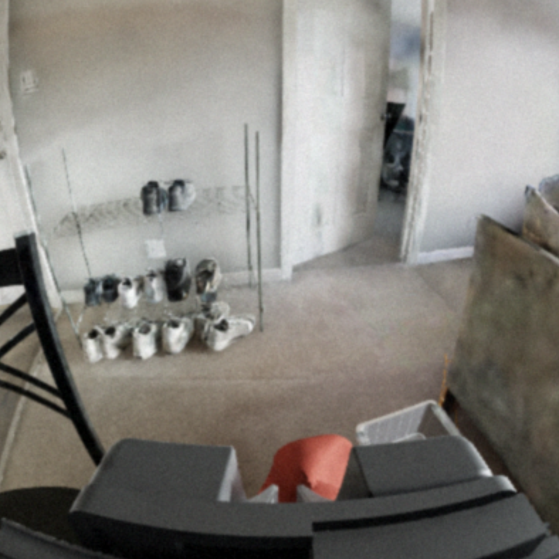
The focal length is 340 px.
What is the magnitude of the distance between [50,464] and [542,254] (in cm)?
161.6

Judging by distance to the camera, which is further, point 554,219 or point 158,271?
point 158,271

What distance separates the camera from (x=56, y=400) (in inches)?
46.30

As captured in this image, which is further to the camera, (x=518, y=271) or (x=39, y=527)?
(x=518, y=271)

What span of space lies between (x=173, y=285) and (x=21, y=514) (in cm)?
119.8

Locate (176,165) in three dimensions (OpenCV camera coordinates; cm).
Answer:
(-51.6, -57.1, 158.4)

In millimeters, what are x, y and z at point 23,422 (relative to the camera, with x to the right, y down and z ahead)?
(-1081, 585, 1054)

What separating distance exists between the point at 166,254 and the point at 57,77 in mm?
1145

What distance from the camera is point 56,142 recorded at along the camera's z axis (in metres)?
1.375

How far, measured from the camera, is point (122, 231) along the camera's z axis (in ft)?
5.570

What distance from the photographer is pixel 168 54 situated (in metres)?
1.295

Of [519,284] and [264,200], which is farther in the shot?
[264,200]

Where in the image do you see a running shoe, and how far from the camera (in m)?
[226,335], 1.482 m

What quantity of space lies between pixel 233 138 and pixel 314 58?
640 mm

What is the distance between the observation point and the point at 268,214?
1814mm

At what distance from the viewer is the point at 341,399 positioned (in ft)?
4.059

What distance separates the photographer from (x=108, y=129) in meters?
1.416

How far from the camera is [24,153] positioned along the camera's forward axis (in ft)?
4.437
